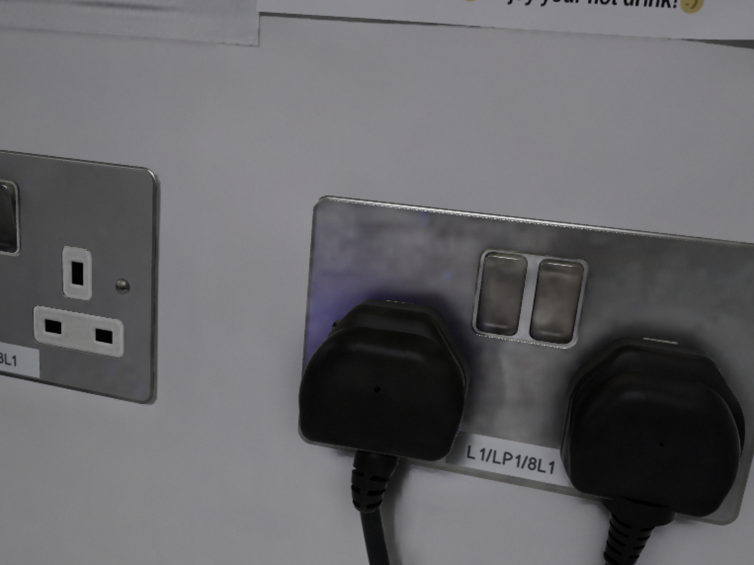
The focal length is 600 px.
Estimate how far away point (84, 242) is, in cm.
21.9
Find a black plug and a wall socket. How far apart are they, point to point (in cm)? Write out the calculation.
Black plug: at (399, 361), depth ≈ 17.6 cm
Wall socket: at (75, 232), depth ≈ 21.9 cm
Offset in the image plane ≈ 12.6 cm
Depth offset = 21.9 − 17.6 = 4.3 cm
Total distance = √(offset in the image plane² + depth offset²) = √(12.6² + 4.3²) = 13.3 cm
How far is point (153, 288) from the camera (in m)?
0.22
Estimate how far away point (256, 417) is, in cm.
21.9
